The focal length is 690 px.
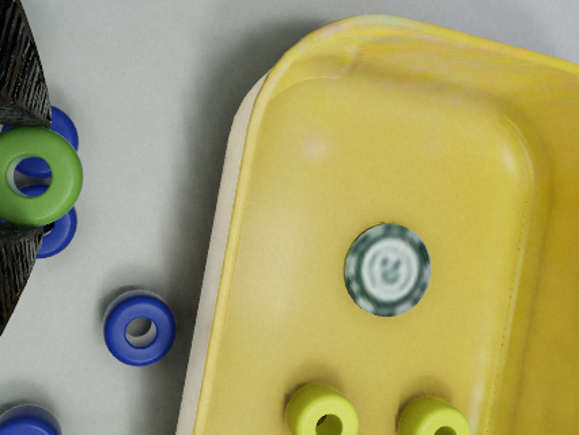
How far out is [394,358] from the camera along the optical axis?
1.028 ft

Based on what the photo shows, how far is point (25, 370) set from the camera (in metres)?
0.27

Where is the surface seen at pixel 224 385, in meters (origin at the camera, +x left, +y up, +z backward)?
(0.027, -0.070, -0.291)

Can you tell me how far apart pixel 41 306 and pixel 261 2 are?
0.504 ft

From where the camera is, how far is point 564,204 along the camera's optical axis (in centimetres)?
31.6

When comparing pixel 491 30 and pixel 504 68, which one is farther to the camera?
pixel 491 30

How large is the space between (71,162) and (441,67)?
0.16 m

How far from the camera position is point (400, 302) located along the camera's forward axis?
1.014ft

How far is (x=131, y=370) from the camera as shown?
11.10 inches

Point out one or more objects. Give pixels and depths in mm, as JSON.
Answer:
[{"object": "blue bead", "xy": [44, 428], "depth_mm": 254}, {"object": "yellow-green bead", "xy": [303, 419], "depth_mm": 282}, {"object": "green white poker chip", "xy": [383, 290], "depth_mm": 307}, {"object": "green bead", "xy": [7, 201], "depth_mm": 181}]

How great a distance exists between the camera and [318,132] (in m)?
0.30

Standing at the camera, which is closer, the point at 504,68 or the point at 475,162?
the point at 504,68

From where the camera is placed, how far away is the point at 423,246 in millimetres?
311

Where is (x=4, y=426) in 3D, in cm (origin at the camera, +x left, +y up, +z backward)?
(10.4, -7.6, -25.1)

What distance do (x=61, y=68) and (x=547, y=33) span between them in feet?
0.73

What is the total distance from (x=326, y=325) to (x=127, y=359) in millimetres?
88

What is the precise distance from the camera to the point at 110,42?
272mm
